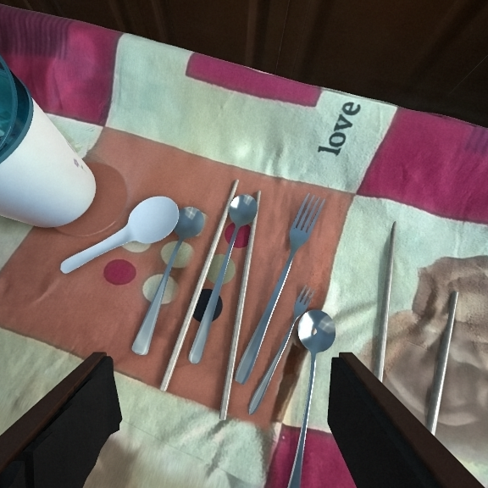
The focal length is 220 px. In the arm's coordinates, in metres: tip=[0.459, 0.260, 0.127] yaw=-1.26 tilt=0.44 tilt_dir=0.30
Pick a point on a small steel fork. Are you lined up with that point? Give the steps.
Small steel fork: at (255, 403)
Where the gripper would land: (228, 334)
Offset right in the picture: about 0.026 m
Offset up in the picture: about -0.063 m
Picture right, in the arm's axes = (cos(yaw), sin(yaw)) = (cos(-1.26), sin(-1.26)) = (0.306, -0.952)
Picture up, in the arm's axes = (-sin(yaw), cos(yaw)) = (0.952, 0.306)
Move = offset right * picture right + offset up * picture up = 0.026 * (0.306, -0.952) + (-0.063) * (0.952, 0.306) = (-0.052, -0.044) m
Goal = tip + move = (0.459, 0.260) + (-0.052, -0.044) = (0.407, 0.216) m
Length of the move = sqrt((-0.052)^2 + (-0.044)^2) = 0.068 m
Lined up (within 0.02 m)? 0.068 >= 0.02, so no
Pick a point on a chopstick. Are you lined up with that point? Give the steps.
Chopstick: at (385, 320)
Where the gripper would land: (228, 334)
Offset right in the picture: about 0.166 m
Offset up in the picture: about 0.013 m
Picture right, in the arm's axes = (cos(yaw), sin(yaw)) = (cos(-1.26), sin(-1.26)) = (0.306, -0.952)
Picture up, in the arm's axes = (-sin(yaw), cos(yaw)) = (0.952, 0.306)
Move = offset right * picture right + offset up * picture up = 0.166 * (0.306, -0.952) + 0.013 * (0.952, 0.306) = (0.063, -0.154) m
Goal = tip + move = (0.459, 0.260) + (0.063, -0.154) = (0.522, 0.106) m
Length of the move = sqrt(0.063^2 + (-0.154)^2) = 0.166 m
Lined up (within 0.02 m)? 0.166 >= 0.02, so no
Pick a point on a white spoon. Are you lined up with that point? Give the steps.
White spoon: at (141, 224)
Where the gripper would land: (228, 334)
Offset right in the picture: about -0.107 m
Offset up in the picture: about 0.125 m
Picture right, in the arm's axes = (cos(yaw), sin(yaw)) = (cos(-1.26), sin(-1.26)) = (0.306, -0.952)
Picture up, in the arm's axes = (-sin(yaw), cos(yaw)) = (0.952, 0.306)
Move = offset right * picture right + offset up * picture up = -0.107 * (0.306, -0.952) + 0.125 * (0.952, 0.306) = (0.086, 0.140) m
Goal = tip + move = (0.459, 0.260) + (0.086, 0.140) = (0.545, 0.400) m
Length of the move = sqrt(0.086^2 + 0.140^2) = 0.164 m
Lined up (within 0.02 m)? 0.164 >= 0.02, so no
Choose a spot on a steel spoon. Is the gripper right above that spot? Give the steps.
Steel spoon: at (192, 219)
Where the gripper would land: (228, 334)
Offset right in the picture: about -0.045 m
Offset up in the picture: about 0.131 m
Picture right, in the arm's axes = (cos(yaw), sin(yaw)) = (cos(-1.26), sin(-1.26)) = (0.306, -0.952)
Picture up, in the arm's axes = (-sin(yaw), cos(yaw)) = (0.952, 0.306)
Move = offset right * picture right + offset up * picture up = -0.045 * (0.306, -0.952) + 0.131 * (0.952, 0.306) = (0.111, 0.083) m
Goal = tip + move = (0.459, 0.260) + (0.111, 0.083) = (0.570, 0.343) m
Length of the move = sqrt(0.111^2 + 0.083^2) = 0.139 m
Lined up (within 0.02 m)? 0.139 >= 0.02, so no
